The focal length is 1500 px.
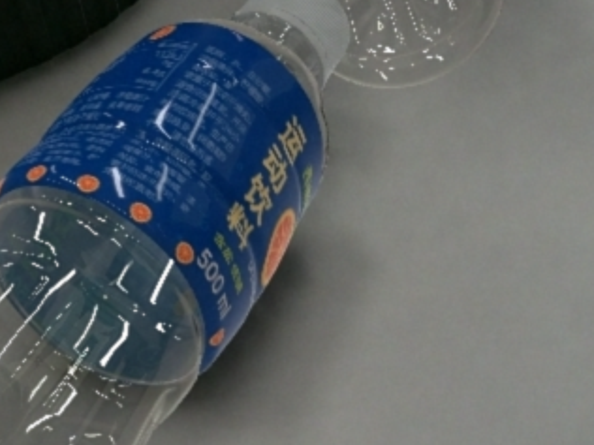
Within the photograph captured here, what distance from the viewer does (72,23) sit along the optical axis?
0.478 meters

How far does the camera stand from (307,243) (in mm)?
398

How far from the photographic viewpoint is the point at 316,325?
0.374 meters

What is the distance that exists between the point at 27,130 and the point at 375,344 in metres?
0.148

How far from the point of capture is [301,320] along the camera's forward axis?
0.377 metres

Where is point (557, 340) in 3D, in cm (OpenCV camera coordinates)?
(6.2, 2.8, 35.8)

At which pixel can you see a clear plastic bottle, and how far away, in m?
(94, 288), 0.313 m

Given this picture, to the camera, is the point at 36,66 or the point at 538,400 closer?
the point at 538,400

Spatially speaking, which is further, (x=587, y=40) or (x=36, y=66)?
(x=36, y=66)

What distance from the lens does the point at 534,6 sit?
18.23 inches

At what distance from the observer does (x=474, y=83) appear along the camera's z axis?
439mm

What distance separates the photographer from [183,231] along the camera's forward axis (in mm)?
327

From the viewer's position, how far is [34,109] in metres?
0.465

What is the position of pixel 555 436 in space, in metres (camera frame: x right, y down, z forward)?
(0.058, 0.048, 0.336)

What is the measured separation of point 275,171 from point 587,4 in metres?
0.151

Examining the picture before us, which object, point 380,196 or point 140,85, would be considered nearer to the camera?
point 140,85

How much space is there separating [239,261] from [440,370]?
0.186ft

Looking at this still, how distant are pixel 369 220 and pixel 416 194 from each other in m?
0.016
